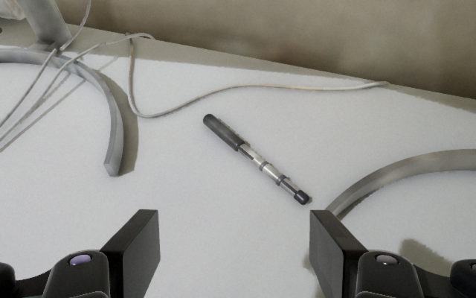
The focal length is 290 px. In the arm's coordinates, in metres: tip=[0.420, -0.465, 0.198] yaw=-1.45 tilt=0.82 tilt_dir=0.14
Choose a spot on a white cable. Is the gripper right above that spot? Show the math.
White cable: at (9, 130)
Going straight down, the gripper lands: below the picture
Offset right in the picture ≈ -0.243 m
Offset up in the picture ≈ 0.159 m
Picture right, in the arm's axes = (cos(yaw), sin(yaw)) = (cos(-1.45), sin(-1.45)) = (0.121, -0.993)
Picture up, in the arm's axes = (-sin(yaw), cos(yaw)) = (0.993, 0.121)
Move = offset right × picture right + offset up × picture up = -0.243 × (0.121, -0.993) + 0.159 × (0.993, 0.121) = (0.128, 0.261) m
New position = tip + move = (0.420, -0.465) + (0.128, 0.261) = (0.548, -0.204) m
Distance to move = √(0.128² + 0.261²) = 0.291 m
Lined up (within 0.02 m)? 0.291 ≥ 0.02, so no
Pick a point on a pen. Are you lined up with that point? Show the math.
Pen: at (263, 164)
Going straight down, the gripper lands: below the picture
Offset right in the picture ≈ 0.023 m
Offset up in the picture ≈ 0.111 m
Picture right, in the arm's axes = (cos(yaw), sin(yaw)) = (cos(-1.45), sin(-1.45)) = (0.121, -0.993)
Picture up, in the arm's axes = (-sin(yaw), cos(yaw)) = (0.993, 0.121)
Move = offset right × picture right + offset up × picture up = 0.023 × (0.121, -0.993) + 0.111 × (0.993, 0.121) = (0.113, -0.009) m
New position = tip + move = (0.420, -0.465) + (0.113, -0.009) = (0.533, -0.474) m
Distance to move = √(0.113² + (-0.009)²) = 0.113 m
Lined up (within 0.02 m)? 0.113 ≥ 0.02, so no
